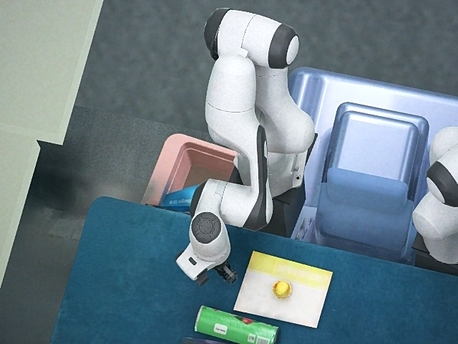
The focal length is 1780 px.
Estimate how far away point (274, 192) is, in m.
4.544
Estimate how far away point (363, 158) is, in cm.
456.8
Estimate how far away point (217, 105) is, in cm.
395.9
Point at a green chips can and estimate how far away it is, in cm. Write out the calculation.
Position in the image: (225, 320)
Opposite edges: (198, 318), (276, 340)
Size in pixels = √((276 - 198)² + (340 - 318)²) = 81 px
Actual size ≈ 20.0 cm
Distance = focal length × actual size / size in pixels = 1780 × 20.0 / 81 = 439.5 cm
